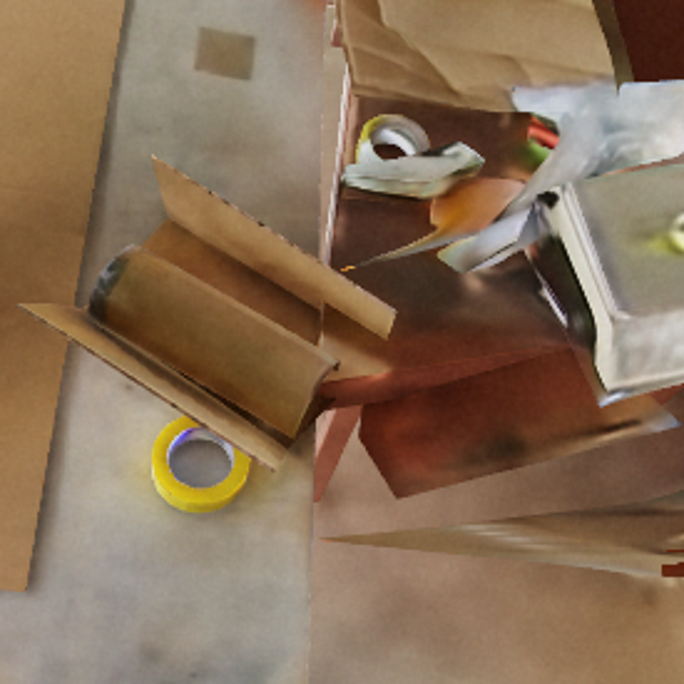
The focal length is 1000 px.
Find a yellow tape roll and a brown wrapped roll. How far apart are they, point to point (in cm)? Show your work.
Yellow tape roll: at (170, 439), depth ≈ 129.8 cm
Brown wrapped roll: at (249, 342), depth ≈ 128.6 cm
Gap in the image plane ≈ 16.3 cm
Depth gap = 129.8 - 128.6 = 1.2 cm
Distance = sqrt(gap in the image plane^2 + depth gap^2) = sqrt(16.3^2 + 1.2^2) = 16.3 cm
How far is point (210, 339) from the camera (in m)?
1.282
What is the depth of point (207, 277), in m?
1.446
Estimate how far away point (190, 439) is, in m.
1.344
